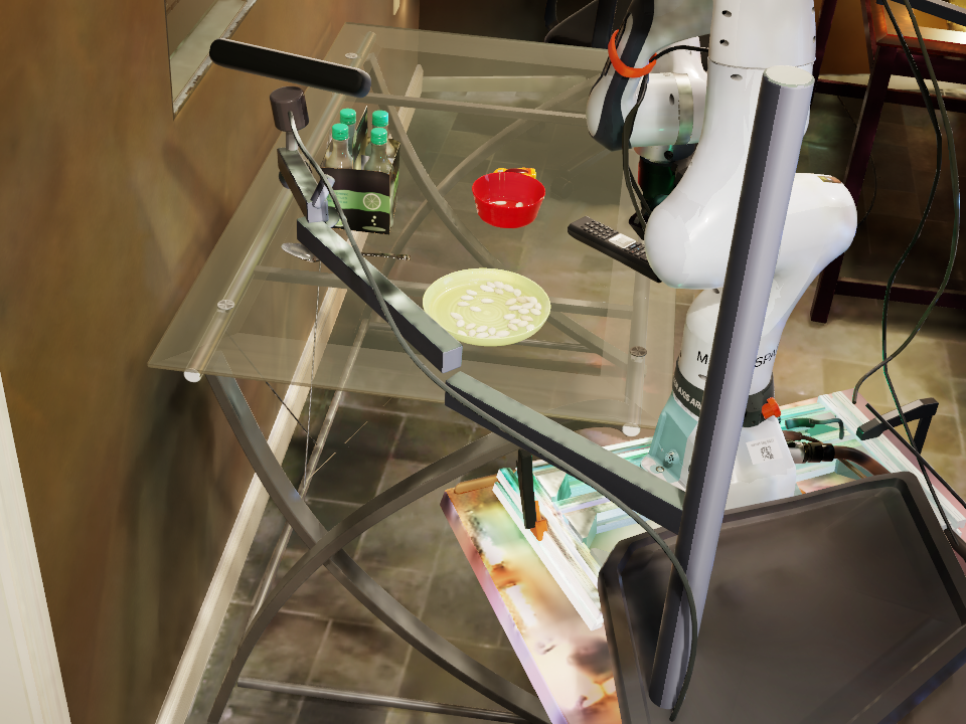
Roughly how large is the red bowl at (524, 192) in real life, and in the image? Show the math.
Real span: about 10.9 cm
Opposite edges: (475, 200), (543, 200)
Span in the image = 543 - 475 = 68 px
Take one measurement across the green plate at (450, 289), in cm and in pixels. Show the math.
Real span: about 18.5 cm
Opposite edges: (423, 307), (550, 307)
Span in the image = 550 - 423 = 127 px
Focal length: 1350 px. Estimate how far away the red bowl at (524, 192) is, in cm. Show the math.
Depth = focal length * real span / span in the image = 1350 * 10.9 / 68 = 216.4 cm
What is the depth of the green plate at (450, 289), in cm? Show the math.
Depth = focal length * real span / span in the image = 1350 * 18.5 / 127 = 196.7 cm
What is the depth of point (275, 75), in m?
1.434
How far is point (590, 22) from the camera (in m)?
3.754
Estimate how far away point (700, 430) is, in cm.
104.2
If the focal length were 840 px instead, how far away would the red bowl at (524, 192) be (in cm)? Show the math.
Depth = focal length * real span / span in the image = 840 * 10.9 / 68 = 134.6 cm
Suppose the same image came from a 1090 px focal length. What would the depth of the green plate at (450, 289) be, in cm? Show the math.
Depth = focal length * real span / span in the image = 1090 * 18.5 / 127 = 158.8 cm
